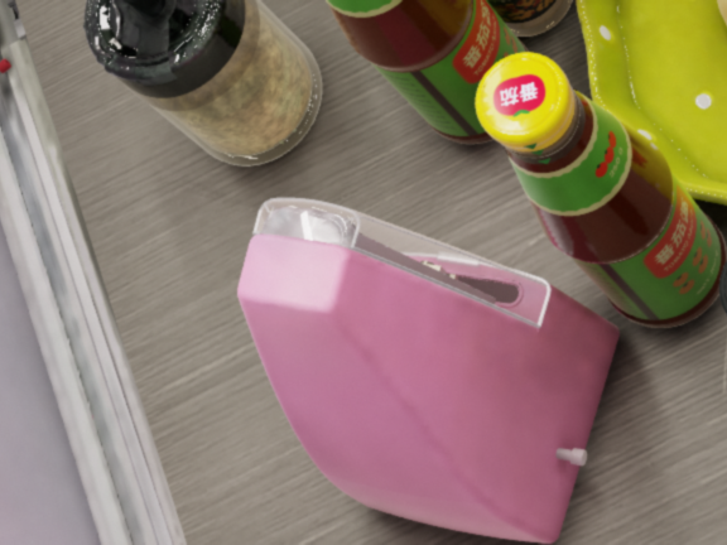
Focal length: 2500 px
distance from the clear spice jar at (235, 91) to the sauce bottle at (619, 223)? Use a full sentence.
Going straight from the clear spice jar at (235, 91) to the sauce bottle at (619, 223) covers 20.2 cm.
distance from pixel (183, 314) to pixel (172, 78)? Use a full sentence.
Going straight from pixel (183, 314) to pixel (172, 78) covers 12.7 cm.
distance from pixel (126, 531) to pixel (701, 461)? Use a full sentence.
Going straight from pixel (126, 531) to pixel (701, 461) covers 27.3 cm.
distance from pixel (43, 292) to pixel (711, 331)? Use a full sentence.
Going straight from pixel (43, 292) to pixel (711, 331) covers 33.3 cm.
